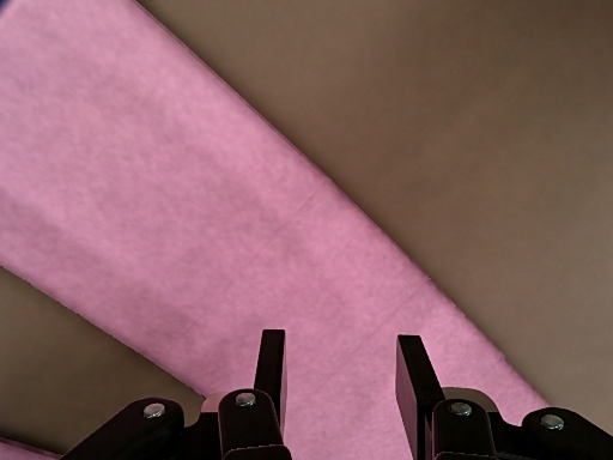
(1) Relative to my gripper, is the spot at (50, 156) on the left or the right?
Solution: Left.
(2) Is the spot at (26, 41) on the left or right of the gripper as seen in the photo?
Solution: Left.
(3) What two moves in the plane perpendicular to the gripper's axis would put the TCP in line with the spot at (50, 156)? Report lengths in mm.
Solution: Left by 108 mm, then up by 55 mm.
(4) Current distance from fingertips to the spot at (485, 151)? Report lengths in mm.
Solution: 155 mm.
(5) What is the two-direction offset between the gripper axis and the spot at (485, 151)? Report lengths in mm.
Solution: Right by 79 mm, then up by 49 mm.
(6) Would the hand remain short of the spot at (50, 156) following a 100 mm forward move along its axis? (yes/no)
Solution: No.
